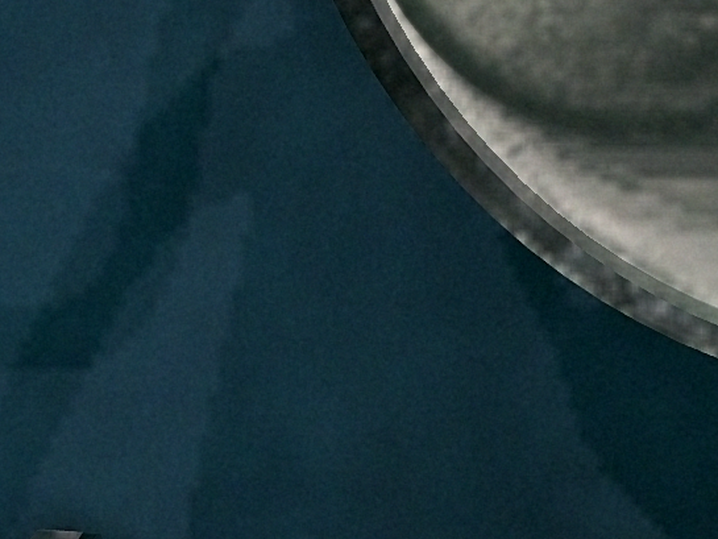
Hey, which is nearer the camera, pixel x=659, y=206 or pixel x=600, y=268?
Pixel x=600, y=268
Is it more than 80 mm from the camera to pixel x=662, y=149? (yes/no)
Yes
Kindly provide the distance between pixel x=659, y=206 and pixel x=713, y=133.
Approximately 45 mm
What depth would a depth sensor at the camera report for pixel x=713, y=133?
Approximately 138 mm
